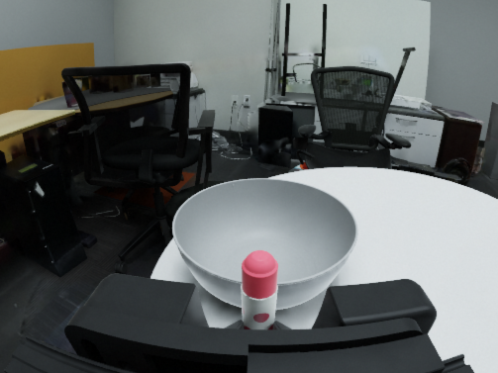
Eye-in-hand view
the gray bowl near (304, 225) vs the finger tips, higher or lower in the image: higher
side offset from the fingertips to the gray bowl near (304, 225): 5.3 centimetres right
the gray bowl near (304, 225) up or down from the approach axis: down
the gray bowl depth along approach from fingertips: 17.9 centimetres
